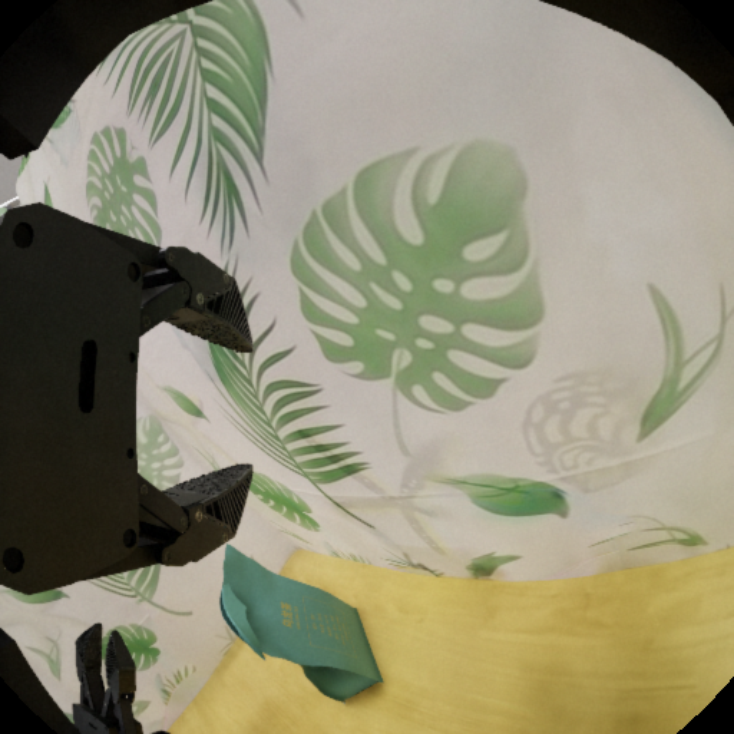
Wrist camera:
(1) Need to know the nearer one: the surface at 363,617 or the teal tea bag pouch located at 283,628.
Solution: the teal tea bag pouch located at 283,628
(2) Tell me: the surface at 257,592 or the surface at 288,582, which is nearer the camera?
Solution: the surface at 257,592
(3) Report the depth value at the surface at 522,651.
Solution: ~23.4 centimeters
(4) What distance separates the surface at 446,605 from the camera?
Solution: ~34.7 centimeters
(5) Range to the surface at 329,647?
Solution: ~29.1 centimeters
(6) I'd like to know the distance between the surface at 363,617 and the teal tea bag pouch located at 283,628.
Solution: ~16.7 centimeters
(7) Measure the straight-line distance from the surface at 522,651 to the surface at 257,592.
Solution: ~31.4 centimeters
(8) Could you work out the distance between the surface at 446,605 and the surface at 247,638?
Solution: ~25.3 centimeters
